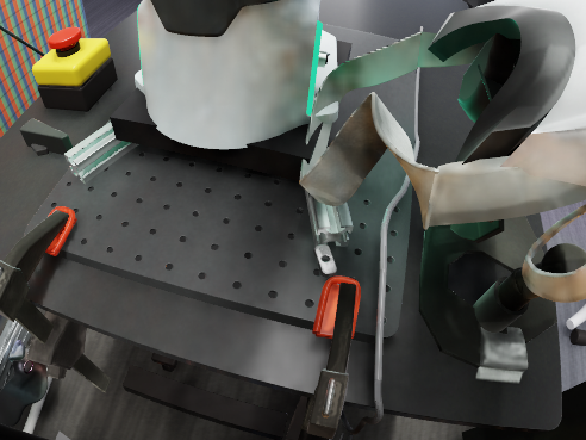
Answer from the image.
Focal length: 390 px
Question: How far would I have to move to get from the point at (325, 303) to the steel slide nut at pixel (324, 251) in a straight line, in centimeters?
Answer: 4.4 cm

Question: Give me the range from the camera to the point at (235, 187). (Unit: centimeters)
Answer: 31.9 cm

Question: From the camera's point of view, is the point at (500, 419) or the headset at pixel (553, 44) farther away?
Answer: the point at (500, 419)

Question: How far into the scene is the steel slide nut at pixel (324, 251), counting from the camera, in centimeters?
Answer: 28.1 cm

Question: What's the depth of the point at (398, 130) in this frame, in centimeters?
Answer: 19.3 cm

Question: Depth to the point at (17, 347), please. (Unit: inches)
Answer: 36.1 in

